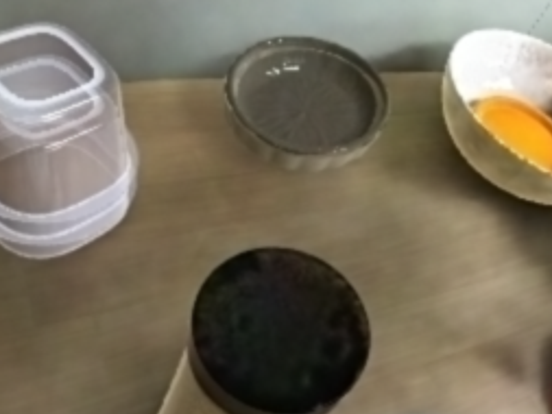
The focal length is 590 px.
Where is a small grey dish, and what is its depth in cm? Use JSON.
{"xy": [332, 105], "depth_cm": 37.1}
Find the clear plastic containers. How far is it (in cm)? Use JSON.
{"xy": [12, 114], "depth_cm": 20.1}
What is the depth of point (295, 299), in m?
0.164
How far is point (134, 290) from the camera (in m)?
0.264
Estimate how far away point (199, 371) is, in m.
0.150
